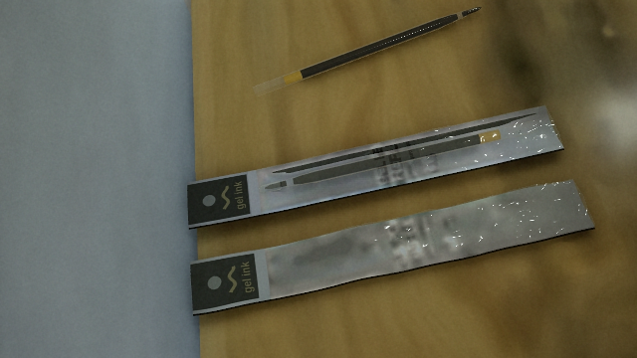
Question: In this picture, how far from the camera is the empty refill packet located at [427, 231]?
Answer: approx. 277 millimetres

Question: How far away does the pen refill located at [272, 86] sit from the point where this was shot?
Answer: approx. 336 millimetres

Question: i need the depth for the spot at pixel [509, 328]
Answer: approx. 254 millimetres

